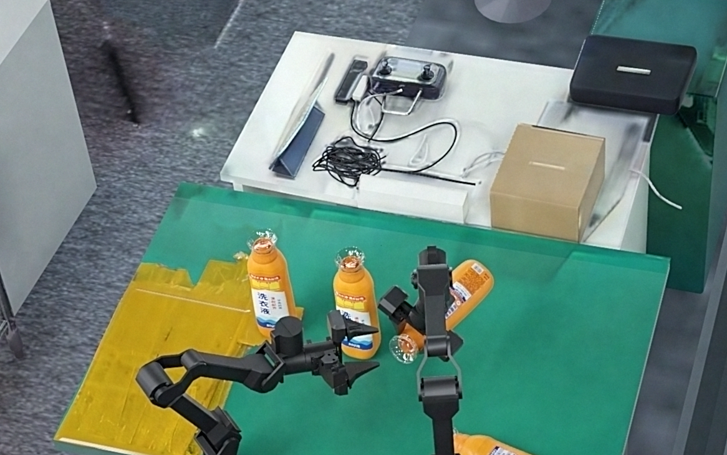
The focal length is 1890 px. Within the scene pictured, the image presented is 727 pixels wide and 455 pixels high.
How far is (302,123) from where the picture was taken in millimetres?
4518

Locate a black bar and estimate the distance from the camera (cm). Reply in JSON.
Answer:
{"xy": [345, 90], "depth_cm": 474.5}

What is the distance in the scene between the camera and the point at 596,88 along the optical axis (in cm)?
461.8

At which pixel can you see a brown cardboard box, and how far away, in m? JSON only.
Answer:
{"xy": [558, 193], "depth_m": 4.277}

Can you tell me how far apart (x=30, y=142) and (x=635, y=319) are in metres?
1.89

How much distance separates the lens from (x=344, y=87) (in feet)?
15.59

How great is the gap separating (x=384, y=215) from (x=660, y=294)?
0.68 m

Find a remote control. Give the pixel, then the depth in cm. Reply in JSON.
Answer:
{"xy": [391, 68], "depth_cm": 474.5}

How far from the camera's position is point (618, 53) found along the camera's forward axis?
469.7 cm

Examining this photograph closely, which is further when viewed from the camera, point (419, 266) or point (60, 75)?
point (60, 75)

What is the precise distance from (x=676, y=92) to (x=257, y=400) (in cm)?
131.6

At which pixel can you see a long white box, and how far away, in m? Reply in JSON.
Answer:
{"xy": [457, 213], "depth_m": 4.389}

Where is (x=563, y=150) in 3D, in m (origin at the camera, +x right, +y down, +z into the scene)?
(0.465, -0.179, 4.372)

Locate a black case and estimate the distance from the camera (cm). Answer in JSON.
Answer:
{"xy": [661, 71], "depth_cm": 464.0}

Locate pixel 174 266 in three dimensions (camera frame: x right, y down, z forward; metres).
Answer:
(-0.439, 0.091, 4.369)

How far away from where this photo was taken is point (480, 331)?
4157 millimetres

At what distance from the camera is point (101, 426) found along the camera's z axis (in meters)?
4.05

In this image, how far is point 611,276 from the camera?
13.908 ft

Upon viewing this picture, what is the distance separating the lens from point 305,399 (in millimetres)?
4063

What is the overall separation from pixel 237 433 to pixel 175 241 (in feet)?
2.39

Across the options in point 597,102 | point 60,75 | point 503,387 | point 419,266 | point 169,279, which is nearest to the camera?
point 419,266

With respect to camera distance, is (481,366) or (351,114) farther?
(351,114)

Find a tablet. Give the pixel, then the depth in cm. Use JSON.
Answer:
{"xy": [298, 148], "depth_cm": 460.7}
